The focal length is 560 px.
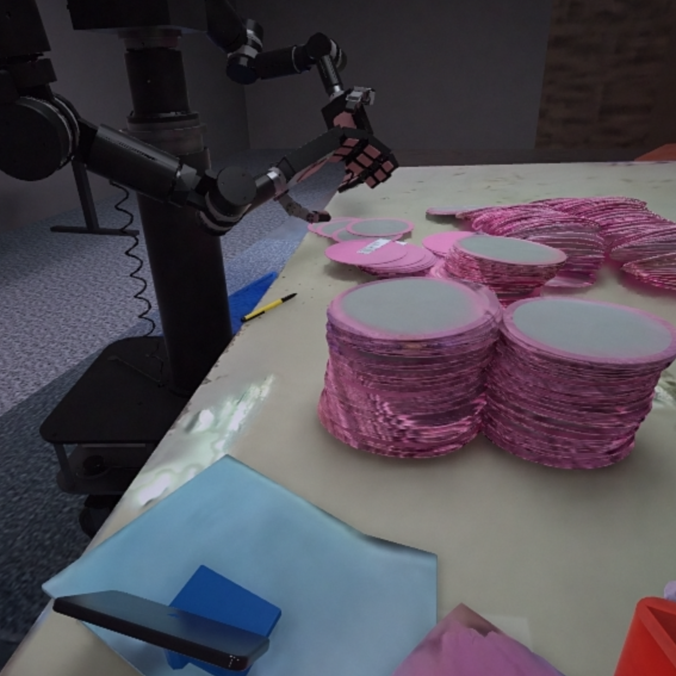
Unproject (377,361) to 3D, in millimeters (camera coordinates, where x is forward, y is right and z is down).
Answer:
(559, 39, 24)

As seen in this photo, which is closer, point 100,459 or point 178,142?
point 178,142

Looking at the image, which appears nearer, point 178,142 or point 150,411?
point 178,142

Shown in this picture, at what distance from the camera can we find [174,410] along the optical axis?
4.322 ft

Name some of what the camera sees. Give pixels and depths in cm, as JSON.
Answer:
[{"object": "black phone", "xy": [203, 639], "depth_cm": 33.0}]

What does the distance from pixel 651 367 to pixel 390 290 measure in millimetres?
281

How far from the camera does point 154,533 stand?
50.0cm

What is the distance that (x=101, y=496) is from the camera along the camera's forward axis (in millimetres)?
1377

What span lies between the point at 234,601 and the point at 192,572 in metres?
0.058

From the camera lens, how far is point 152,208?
1.179m

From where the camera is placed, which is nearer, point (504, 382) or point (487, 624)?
point (487, 624)

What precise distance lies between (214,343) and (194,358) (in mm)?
57

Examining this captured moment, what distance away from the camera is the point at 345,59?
1654 millimetres

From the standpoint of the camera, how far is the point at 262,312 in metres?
0.945

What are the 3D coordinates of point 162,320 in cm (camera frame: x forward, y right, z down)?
(131.9, -41.7, -4.3)

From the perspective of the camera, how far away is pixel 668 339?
544 millimetres

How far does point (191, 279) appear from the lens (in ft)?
4.091

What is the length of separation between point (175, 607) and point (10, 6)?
2.362 feet
